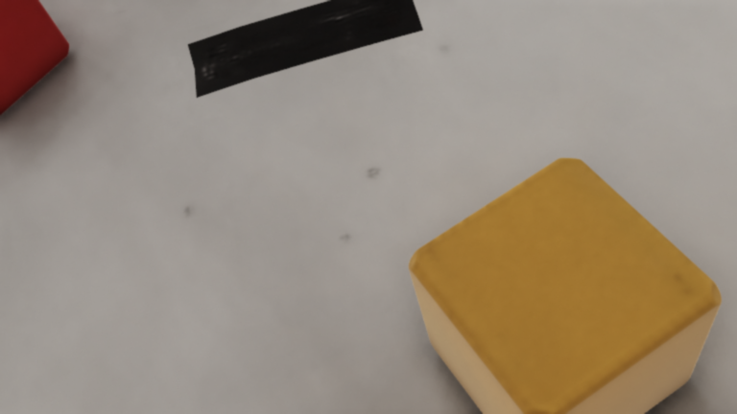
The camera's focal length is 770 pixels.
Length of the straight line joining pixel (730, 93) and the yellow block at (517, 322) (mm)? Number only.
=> 128
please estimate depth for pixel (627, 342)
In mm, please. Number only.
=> 151
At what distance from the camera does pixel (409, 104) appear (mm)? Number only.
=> 259
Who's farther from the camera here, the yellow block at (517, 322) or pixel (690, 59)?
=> pixel (690, 59)
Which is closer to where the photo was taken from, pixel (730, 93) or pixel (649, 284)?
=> pixel (649, 284)
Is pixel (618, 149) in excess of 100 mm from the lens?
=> Yes
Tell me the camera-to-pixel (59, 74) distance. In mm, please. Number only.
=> 302
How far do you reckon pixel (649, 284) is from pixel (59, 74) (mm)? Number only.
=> 240
